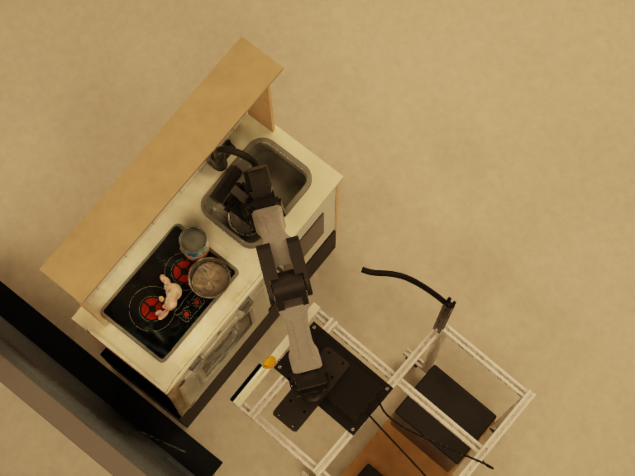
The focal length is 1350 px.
- Measure the straight-line distance from the silver pot at pixel 214,280 to the pink plush toy at pixel 172,288.
[a] 7 centimeters [b] 10 centimeters
- [b] 10 centimeters
- The pink plush toy at pixel 172,288 is how far from the camera?
[a] 310 centimeters [b] 214 centimeters
- [a] 310 centimeters
- Estimate the distance that separates the oven door at pixel 257,311 and the spot at pixel 97,7.
[a] 66 centimeters [b] 216 centimeters [c] 119 centimeters
- [c] 119 centimeters
- Which is the closer of the two, the silver pot at pixel 214,280 or the spot at pixel 76,206?
[a] the spot at pixel 76,206 [b] the silver pot at pixel 214,280
- [b] the silver pot at pixel 214,280
- Give the depth of the oven door at pixel 257,311 relative to the camera.
[a] 228 centimeters [b] 342 centimeters
- [b] 342 centimeters
